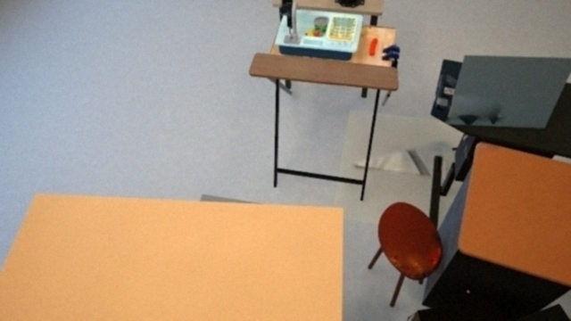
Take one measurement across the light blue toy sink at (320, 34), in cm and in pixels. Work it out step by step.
Actual size ≈ 39.2 cm
Opposite edges: (278, 30), (359, 38)
Size in the image = √((359 - 278)² + (38 - 30)²) = 81 px
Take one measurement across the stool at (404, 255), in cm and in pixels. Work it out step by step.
Actual size ≈ 29.4 cm
Opposite edges: (379, 223), (423, 279)
Size in the image = √((423 - 379)² + (279 - 223)²) = 71 px
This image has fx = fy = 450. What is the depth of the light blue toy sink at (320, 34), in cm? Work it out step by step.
Depth = focal length · actual size / size in the image = 450 · 39.2 / 81 = 217.8 cm
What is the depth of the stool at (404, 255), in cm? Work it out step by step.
Depth = focal length · actual size / size in the image = 450 · 29.4 / 71 = 186.3 cm
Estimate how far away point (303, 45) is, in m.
2.10
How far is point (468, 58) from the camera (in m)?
1.80
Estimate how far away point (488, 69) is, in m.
1.82
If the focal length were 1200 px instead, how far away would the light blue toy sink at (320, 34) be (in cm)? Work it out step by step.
Depth = focal length · actual size / size in the image = 1200 · 39.2 / 81 = 580.7 cm
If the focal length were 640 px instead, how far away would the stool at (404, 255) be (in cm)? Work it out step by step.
Depth = focal length · actual size / size in the image = 640 · 29.4 / 71 = 265.0 cm
